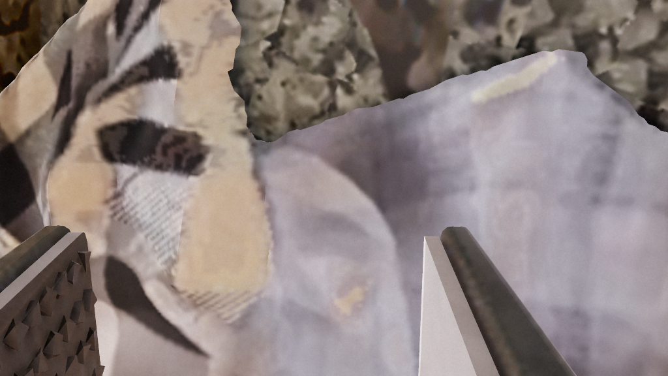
What's the as-the-crow-flies distance from the point at [578, 175] to the point at [278, 293]?
A: 17 centimeters
B: 8 centimeters
C: 35 centimeters
Answer: B
I need to know: is the point at [578, 175] over 11 centimeters from the camera?
A: Yes
B: No
Answer: A
Which is further off, the point at [278, 293] or the point at [577, 102]?
A: the point at [577, 102]
B: the point at [278, 293]
Answer: B
depth from camera for the point at [114, 290]
A: 10 centimeters
B: 17 centimeters
Answer: B
How far away from the viewer does the point at [226, 136] sit?
A: 30 centimeters
B: 16 centimeters
Answer: B
Work out how far the point at [541, 176] is from the camera's viewpoint.
A: 25 centimeters
B: 44 centimeters
C: 77 centimeters
D: 14 centimeters
Answer: D
Measure the point at [226, 136] to the point at [541, 176], straight line.
A: 13 centimeters
B: 7 centimeters
Answer: B
What's the z-distance of the point at [293, 168] from the camera?
A: 16 centimeters
B: 59 centimeters
C: 30 centimeters
D: 8 centimeters
Answer: A
